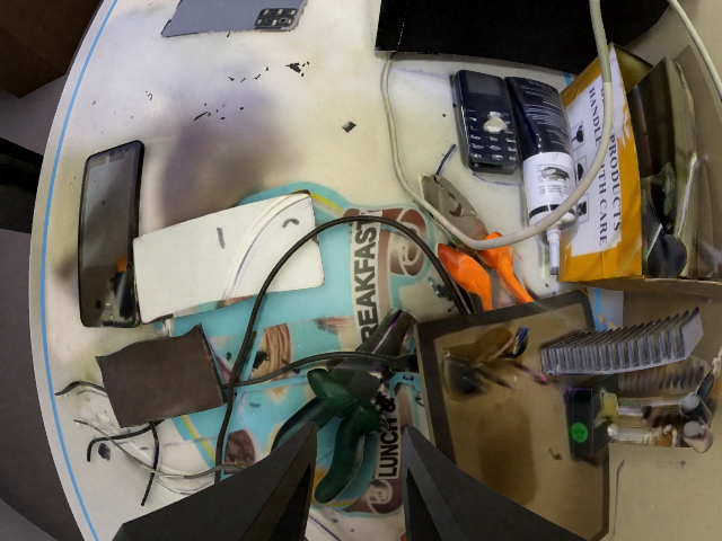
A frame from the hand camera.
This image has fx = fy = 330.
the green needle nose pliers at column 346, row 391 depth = 215 mm
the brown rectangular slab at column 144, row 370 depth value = 218 mm
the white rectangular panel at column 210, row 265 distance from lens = 228 mm
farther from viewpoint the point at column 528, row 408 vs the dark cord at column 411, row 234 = the dark cord at column 411, row 234
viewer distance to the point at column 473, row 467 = 158 mm
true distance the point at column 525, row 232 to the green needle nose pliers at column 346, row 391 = 152 mm
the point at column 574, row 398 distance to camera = 180 mm
